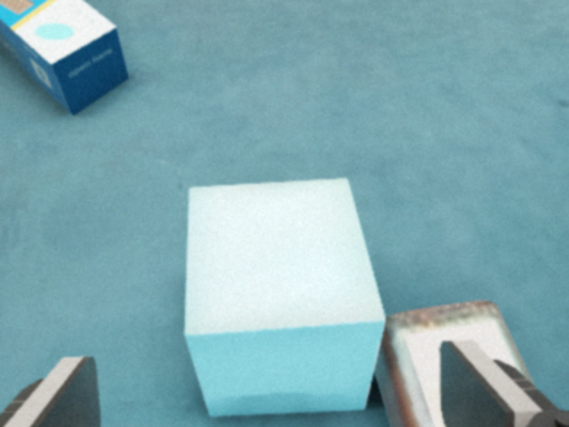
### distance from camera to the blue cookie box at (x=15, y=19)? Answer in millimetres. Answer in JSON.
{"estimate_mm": 338}

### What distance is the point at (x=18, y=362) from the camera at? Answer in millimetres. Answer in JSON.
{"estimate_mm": 258}

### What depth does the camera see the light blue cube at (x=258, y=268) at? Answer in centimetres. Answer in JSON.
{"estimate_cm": 20.7}

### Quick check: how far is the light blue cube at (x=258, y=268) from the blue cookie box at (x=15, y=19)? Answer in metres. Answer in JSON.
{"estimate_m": 0.250}

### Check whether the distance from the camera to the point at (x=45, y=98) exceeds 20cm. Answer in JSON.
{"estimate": true}

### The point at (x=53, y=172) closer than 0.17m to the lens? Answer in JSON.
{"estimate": false}

